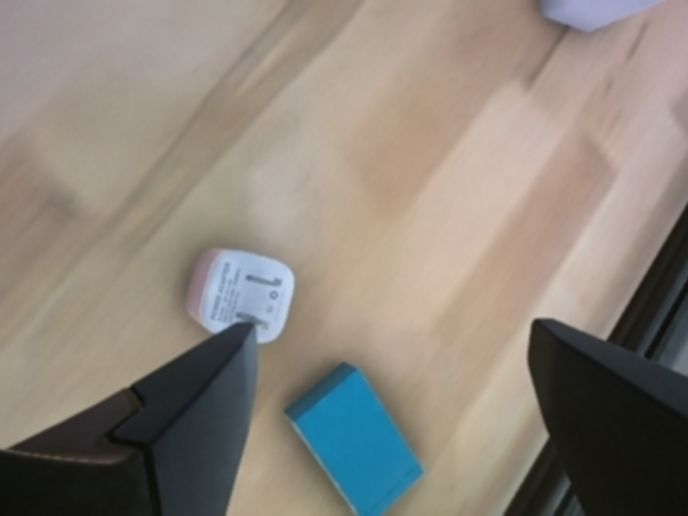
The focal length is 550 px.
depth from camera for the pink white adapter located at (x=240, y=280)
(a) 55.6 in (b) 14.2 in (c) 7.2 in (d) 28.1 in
c
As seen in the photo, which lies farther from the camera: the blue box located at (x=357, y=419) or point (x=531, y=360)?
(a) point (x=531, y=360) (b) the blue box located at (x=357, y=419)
b
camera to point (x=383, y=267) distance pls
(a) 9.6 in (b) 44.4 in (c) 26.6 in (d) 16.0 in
a
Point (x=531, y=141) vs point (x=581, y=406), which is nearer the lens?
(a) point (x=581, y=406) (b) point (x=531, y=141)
a
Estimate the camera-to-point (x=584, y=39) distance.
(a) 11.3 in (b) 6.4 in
a
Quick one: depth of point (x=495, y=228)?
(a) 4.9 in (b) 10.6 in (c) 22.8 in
b
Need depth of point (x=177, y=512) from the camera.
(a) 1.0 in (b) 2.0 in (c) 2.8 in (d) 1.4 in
c
